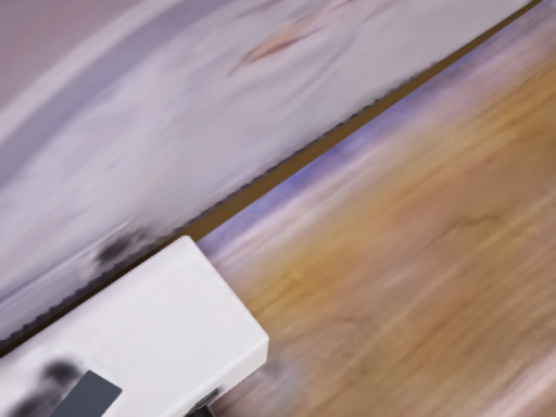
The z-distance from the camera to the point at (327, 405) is 38.8 centimeters.
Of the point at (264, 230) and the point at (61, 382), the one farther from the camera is the point at (264, 230).
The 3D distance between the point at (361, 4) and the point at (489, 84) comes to 16.2 centimeters.
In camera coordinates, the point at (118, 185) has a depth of 33.9 centimeters.
